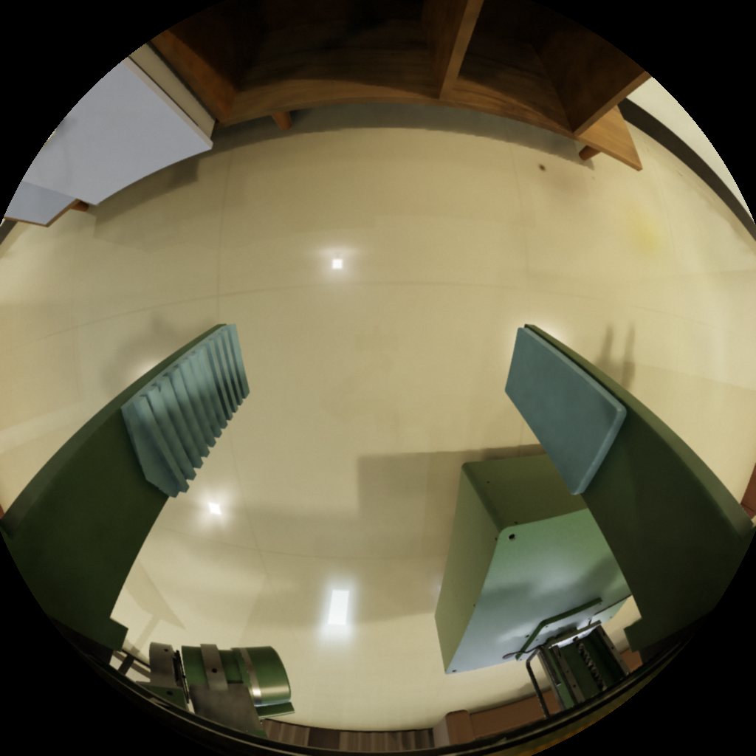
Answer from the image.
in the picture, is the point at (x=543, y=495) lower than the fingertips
yes
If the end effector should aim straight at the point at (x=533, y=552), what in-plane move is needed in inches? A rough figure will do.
9 inches to the right / 13 inches down
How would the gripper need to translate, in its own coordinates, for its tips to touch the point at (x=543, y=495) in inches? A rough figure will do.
10 inches to the right / 11 inches down / 6 inches forward
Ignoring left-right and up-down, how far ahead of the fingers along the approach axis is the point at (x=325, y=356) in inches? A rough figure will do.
approx. 15 inches
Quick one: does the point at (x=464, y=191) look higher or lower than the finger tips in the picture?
higher
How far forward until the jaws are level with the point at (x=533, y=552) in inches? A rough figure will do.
approx. 3 inches
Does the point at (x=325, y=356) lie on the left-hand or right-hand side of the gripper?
left
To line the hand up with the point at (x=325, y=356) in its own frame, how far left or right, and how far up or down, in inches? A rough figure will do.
4 inches to the left / 7 inches down
